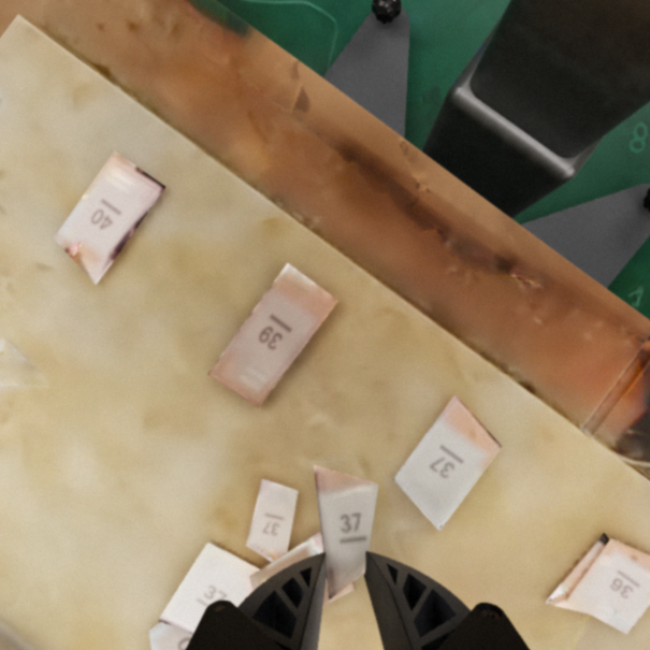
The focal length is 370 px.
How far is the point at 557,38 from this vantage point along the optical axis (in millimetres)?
206

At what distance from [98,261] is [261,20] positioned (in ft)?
3.343

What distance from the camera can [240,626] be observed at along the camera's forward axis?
0.091 metres

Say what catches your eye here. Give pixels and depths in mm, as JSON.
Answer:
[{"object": "folded paper tag", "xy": [619, 571], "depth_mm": 178}, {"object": "white tag", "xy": [342, 496], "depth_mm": 155}]

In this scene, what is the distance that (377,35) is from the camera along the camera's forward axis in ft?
2.843

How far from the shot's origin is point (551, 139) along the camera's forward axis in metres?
0.267

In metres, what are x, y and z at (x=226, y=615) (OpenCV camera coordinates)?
(-0.026, 0.075, 0.095)

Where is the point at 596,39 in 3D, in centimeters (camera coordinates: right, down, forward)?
(14.2, -14.8, 19.4)

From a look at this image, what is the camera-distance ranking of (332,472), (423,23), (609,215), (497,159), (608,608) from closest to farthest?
1. (332,472)
2. (608,608)
3. (497,159)
4. (609,215)
5. (423,23)

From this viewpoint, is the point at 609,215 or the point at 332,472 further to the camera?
the point at 609,215

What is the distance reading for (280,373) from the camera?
0.187 metres

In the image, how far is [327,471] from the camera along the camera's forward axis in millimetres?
156

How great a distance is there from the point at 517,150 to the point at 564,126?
0.124ft

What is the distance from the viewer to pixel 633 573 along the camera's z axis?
17.8 cm

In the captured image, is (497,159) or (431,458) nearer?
(431,458)

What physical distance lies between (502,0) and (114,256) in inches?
45.64

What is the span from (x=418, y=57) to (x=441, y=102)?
0.402ft

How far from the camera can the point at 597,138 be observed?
0.247m
